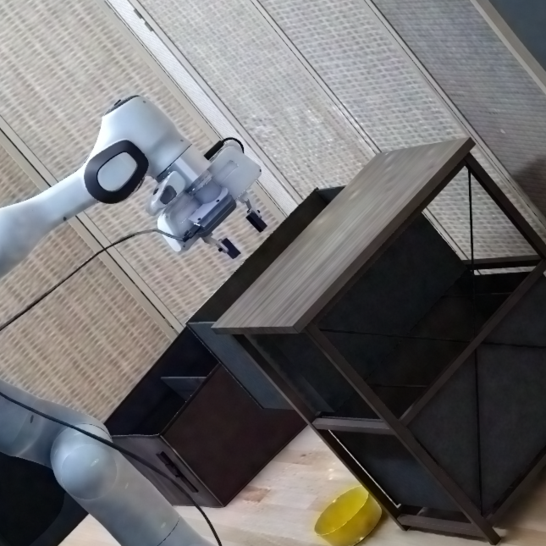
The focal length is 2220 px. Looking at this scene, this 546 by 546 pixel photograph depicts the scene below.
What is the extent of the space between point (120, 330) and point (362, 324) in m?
1.46

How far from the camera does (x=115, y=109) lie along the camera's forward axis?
11.885 feet

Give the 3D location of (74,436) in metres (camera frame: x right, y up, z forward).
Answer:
(-0.331, -0.273, 3.723)

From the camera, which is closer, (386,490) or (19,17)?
(386,490)

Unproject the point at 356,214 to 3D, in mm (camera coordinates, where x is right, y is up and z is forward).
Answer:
(128, 89, 3397)

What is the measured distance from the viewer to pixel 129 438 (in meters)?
4.30

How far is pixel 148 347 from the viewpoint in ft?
16.06

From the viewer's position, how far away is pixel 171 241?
364.5cm

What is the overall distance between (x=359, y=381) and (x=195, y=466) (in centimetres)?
103.0

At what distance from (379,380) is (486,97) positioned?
52.0 cm

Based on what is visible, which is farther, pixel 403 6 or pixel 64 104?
pixel 64 104

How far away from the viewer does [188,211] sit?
364.7 cm

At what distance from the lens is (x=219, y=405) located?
165.99 inches

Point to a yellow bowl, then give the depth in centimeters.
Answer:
[350,522], 364.3 centimeters

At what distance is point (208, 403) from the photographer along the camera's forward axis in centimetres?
420.7

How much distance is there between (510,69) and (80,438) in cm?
103.4

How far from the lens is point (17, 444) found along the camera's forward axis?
3.73 m
